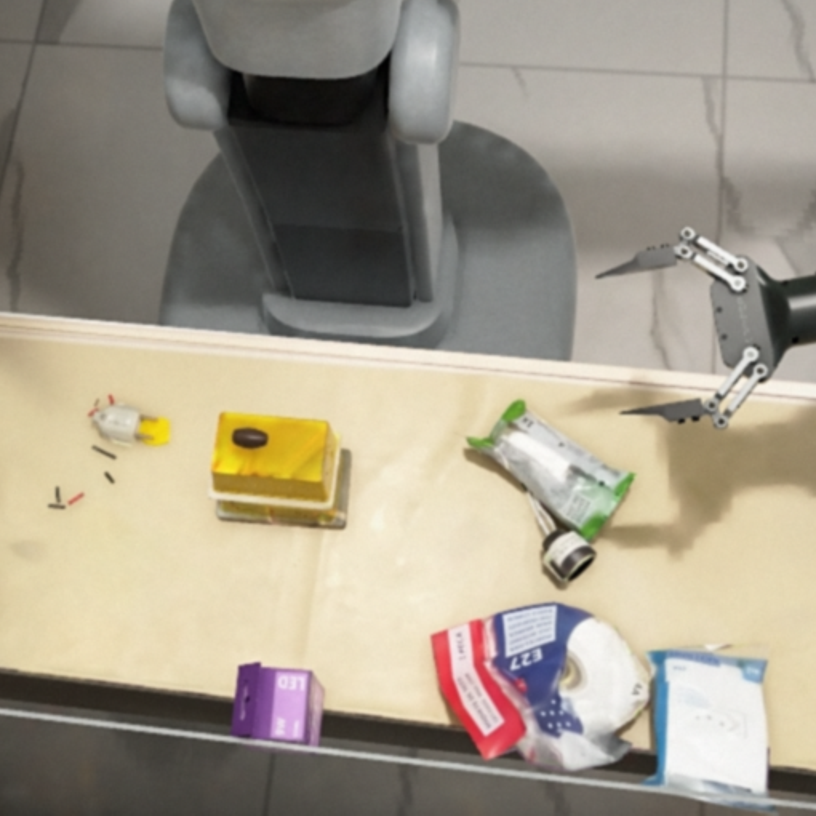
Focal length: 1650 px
How far away does the purple bulb carton sit from the point where this was shot? Report lengths in feet. Roughly is fine. Answer: 4 feet
Does the yellow junction box at pixel <256, 456> surpass 0.2 feet in width? Answer: yes
What's the depth to the yellow junction box at pixel <256, 456>? Report lengths in feet. Roughly is fine. Answer: 5 feet
